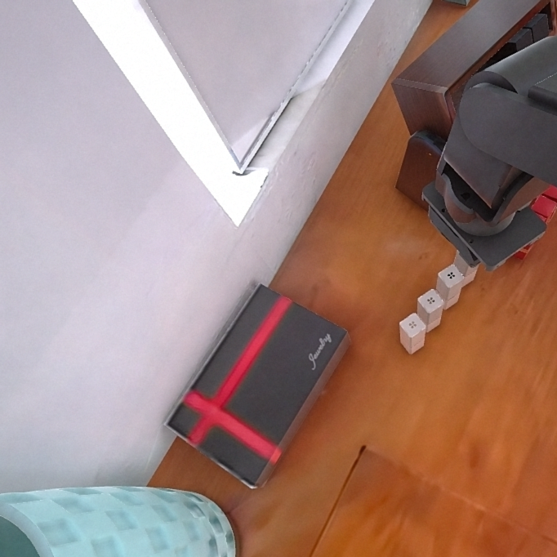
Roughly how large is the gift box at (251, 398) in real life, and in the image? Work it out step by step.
Real span ≈ 20.3 cm
Endpoints: (210, 459), (310, 311)
Span in pixels = √((310 − 210)² + (459 − 311)²) = 179 px
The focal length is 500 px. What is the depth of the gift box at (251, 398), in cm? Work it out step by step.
Depth = focal length × real span ÷ span in pixels = 500 × 20.3 ÷ 179 = 56.7 cm
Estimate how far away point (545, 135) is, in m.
0.28
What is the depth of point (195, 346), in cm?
57.4
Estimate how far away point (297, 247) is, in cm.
67.9
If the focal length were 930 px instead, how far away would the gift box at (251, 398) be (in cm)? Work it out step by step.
Depth = focal length × real span ÷ span in pixels = 930 × 20.3 ÷ 179 = 105.5 cm
